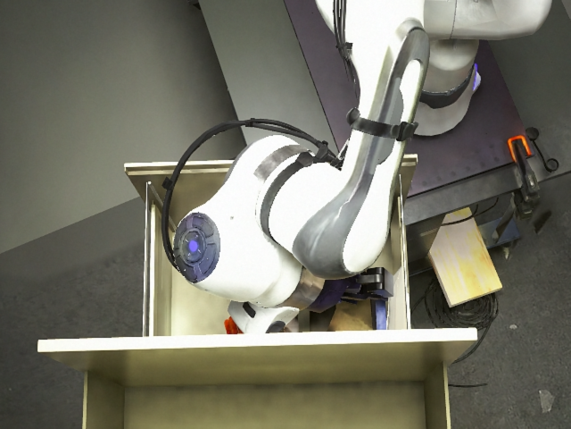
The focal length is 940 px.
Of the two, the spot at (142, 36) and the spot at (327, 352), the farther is the spot at (142, 36).
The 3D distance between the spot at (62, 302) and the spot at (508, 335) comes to 1.14 metres.
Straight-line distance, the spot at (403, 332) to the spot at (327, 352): 0.08 metres.
